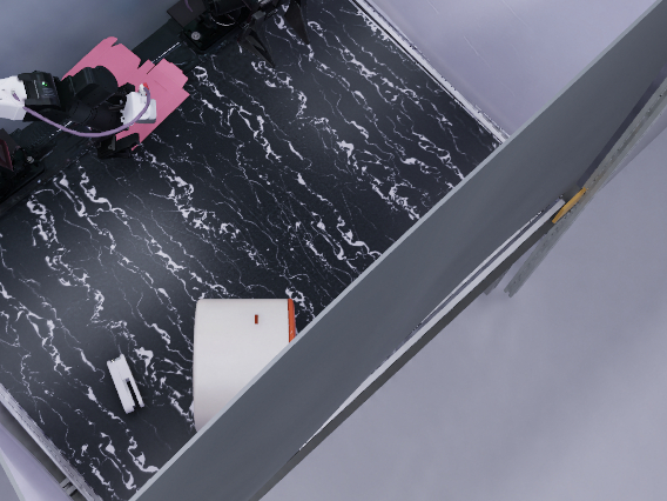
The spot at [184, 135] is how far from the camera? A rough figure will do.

Approx. 219 centimeters.

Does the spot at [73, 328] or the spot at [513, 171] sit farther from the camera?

The spot at [73, 328].

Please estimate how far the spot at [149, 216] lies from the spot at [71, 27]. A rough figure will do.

Approx. 48 centimeters.

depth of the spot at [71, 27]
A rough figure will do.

Approx. 226 centimeters.

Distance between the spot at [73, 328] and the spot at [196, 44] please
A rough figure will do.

Approx. 67 centimeters.

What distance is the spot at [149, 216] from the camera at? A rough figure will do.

Approx. 212 centimeters.

